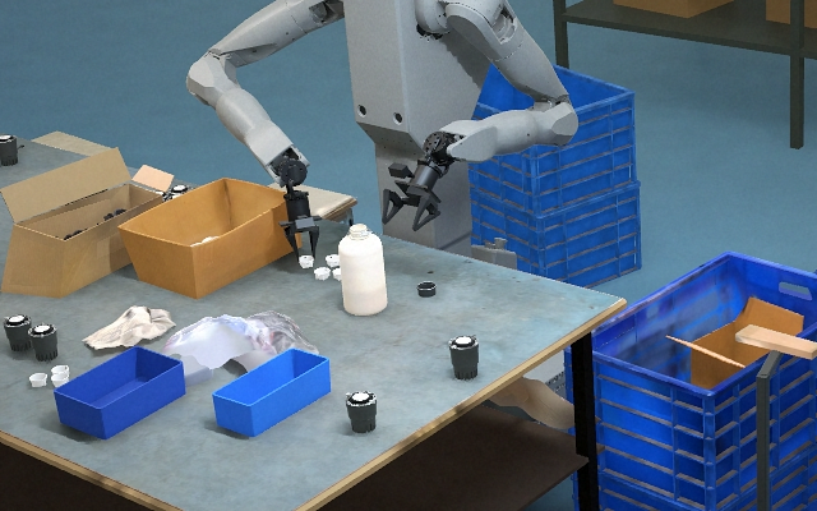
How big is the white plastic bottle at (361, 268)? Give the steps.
Actual span: about 21.5 cm
Edge pixels: (358, 223), (366, 315)
Span in the image = sqrt((366 - 358)^2 + (315 - 223)^2) = 92 px
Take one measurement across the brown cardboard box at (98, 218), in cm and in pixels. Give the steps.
Actual span: about 41.3 cm
Edge pixels: (7, 251), (161, 196)
Span in the image = sqrt((161 - 7)^2 + (251 - 196)^2) = 164 px
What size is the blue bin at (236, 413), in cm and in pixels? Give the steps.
Actual span: about 27.4 cm
Edge pixels: (217, 424), (329, 360)
Span in the image = sqrt((329 - 217)^2 + (424 - 360)^2) = 129 px
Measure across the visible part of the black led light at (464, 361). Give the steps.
Actual span: about 9.2 cm
Edge pixels: (464, 336), (464, 379)
Span in the image = 379 - 336 = 43 px
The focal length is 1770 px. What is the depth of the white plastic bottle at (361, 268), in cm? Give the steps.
Distance = focal length * actual span / span in the image = 1770 * 21.5 / 92 = 413.6 cm
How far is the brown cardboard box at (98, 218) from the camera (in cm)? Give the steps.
Distance = focal length * actual span / span in the image = 1770 * 41.3 / 164 = 445.7 cm
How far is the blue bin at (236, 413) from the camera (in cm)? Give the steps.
Distance = focal length * actual span / span in the image = 1770 * 27.4 / 129 = 376.0 cm
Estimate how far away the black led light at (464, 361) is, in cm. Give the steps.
Distance = focal length * actual span / span in the image = 1770 * 9.2 / 43 = 378.7 cm
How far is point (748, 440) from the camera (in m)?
4.243
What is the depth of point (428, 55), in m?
4.340
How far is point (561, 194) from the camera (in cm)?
590.7
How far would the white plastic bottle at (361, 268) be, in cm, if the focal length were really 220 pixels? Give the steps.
Distance = focal length * actual span / span in the image = 220 * 21.5 / 92 = 51.4 cm
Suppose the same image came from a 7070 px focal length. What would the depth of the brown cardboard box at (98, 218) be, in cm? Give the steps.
Distance = focal length * actual span / span in the image = 7070 * 41.3 / 164 = 1780.4 cm
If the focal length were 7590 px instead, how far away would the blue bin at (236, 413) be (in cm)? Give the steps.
Distance = focal length * actual span / span in the image = 7590 * 27.4 / 129 = 1612.1 cm
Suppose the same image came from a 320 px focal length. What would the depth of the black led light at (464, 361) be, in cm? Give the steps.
Distance = focal length * actual span / span in the image = 320 * 9.2 / 43 = 68.5 cm
